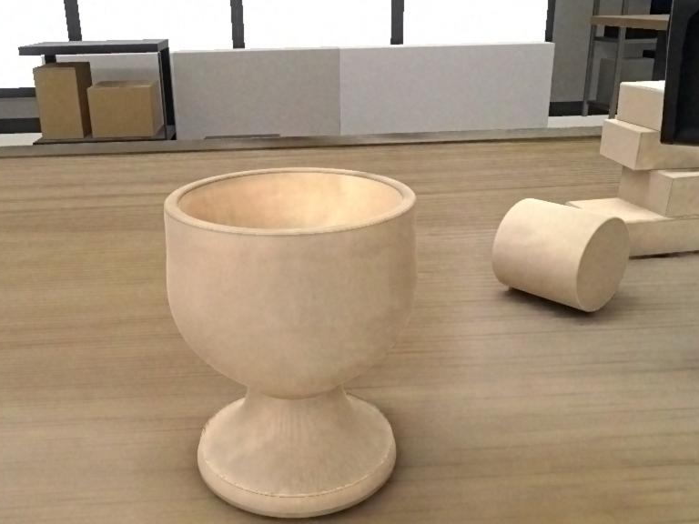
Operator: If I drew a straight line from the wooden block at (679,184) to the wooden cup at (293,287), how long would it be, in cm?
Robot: about 19.5 cm
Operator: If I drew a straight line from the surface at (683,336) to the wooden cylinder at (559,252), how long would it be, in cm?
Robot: about 4.1 cm
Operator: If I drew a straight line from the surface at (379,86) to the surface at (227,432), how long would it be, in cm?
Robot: about 193.5 cm
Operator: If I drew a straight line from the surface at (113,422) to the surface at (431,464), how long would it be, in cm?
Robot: about 7.3 cm
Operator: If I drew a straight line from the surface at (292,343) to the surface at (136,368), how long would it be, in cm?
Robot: about 8.6 cm
